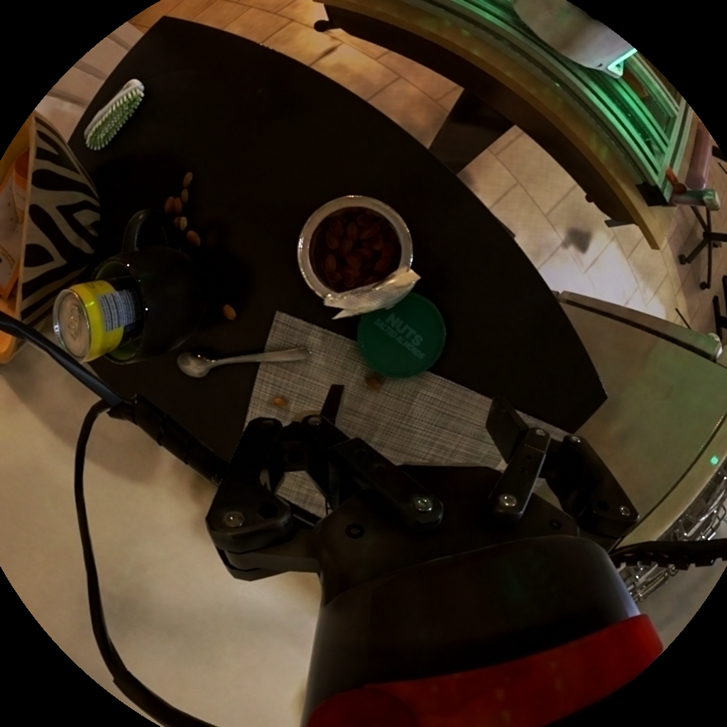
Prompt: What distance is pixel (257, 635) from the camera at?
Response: 23.0 cm

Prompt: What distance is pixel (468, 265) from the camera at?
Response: 25.8 cm

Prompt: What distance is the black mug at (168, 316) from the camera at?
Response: 19.1 cm

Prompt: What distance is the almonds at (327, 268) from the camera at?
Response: 22.5 cm

